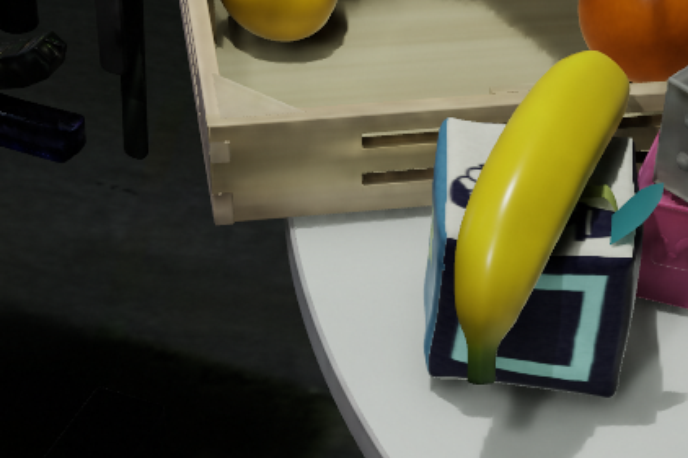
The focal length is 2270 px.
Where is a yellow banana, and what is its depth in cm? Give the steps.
Location: (555, 160)
Edges: (472, 187), (562, 230)
Apparent size = sqrt((562 - 472)^2 + (230 - 187)^2) = 100 px
Real size: about 3.8 cm
Depth = focal length * real size / apparent size = 2270 * 3.8 / 100 = 86.3 cm
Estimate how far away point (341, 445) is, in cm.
195.5
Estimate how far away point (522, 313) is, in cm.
90.1
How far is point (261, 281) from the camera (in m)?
2.102
